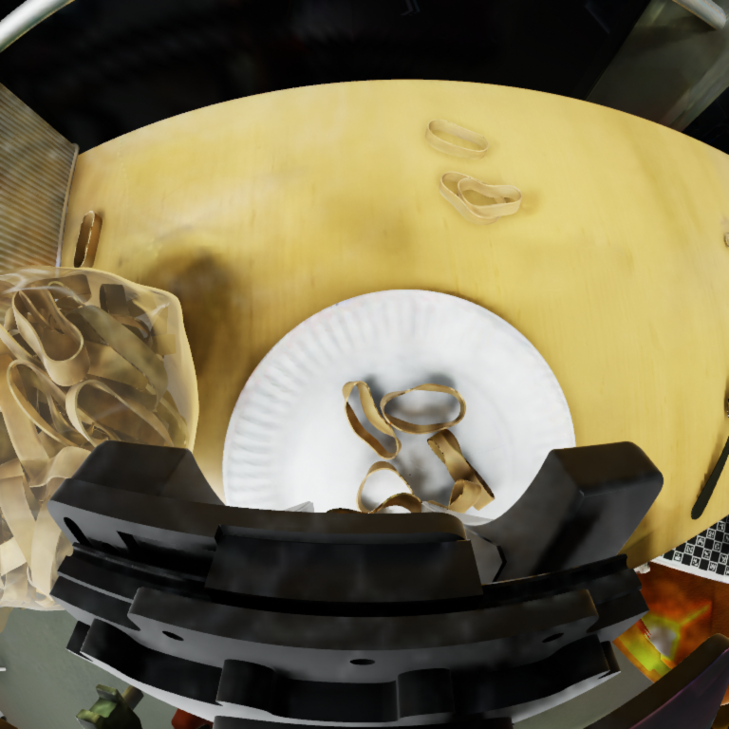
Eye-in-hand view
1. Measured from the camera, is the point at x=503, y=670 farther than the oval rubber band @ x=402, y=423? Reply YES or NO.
NO
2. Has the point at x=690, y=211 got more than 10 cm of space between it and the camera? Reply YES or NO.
YES
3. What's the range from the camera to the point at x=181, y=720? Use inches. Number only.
7.2
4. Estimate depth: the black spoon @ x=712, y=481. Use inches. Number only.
8.0
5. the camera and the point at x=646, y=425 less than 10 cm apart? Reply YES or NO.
NO
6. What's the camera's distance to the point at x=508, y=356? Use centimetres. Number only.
21.3
